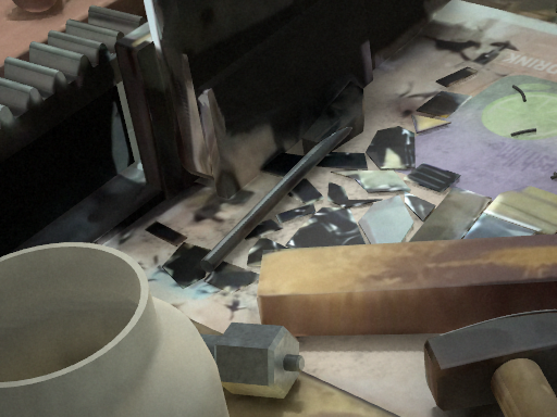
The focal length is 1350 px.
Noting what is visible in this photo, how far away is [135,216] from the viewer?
815 millimetres

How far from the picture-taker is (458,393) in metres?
0.614

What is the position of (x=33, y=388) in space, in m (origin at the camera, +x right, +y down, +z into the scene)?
(-0.073, 0.054, 0.403)

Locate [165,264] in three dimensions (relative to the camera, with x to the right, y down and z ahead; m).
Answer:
(-0.064, 0.032, 0.770)

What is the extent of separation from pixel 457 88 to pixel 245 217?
197 millimetres

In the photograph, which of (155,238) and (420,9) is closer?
(155,238)

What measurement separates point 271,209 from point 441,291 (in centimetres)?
15.4

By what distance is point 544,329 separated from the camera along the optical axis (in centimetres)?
62.1

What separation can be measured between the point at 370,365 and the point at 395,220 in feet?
0.406

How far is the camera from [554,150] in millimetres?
816

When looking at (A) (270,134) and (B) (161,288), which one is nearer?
(B) (161,288)

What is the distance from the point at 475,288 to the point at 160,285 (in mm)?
185

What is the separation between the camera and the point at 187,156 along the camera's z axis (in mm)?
820

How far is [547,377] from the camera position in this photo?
0.620 metres

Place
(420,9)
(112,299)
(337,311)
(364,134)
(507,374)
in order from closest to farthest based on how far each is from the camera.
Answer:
(112,299)
(507,374)
(337,311)
(364,134)
(420,9)

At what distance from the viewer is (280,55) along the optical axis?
828 millimetres

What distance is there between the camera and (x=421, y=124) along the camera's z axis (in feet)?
2.817
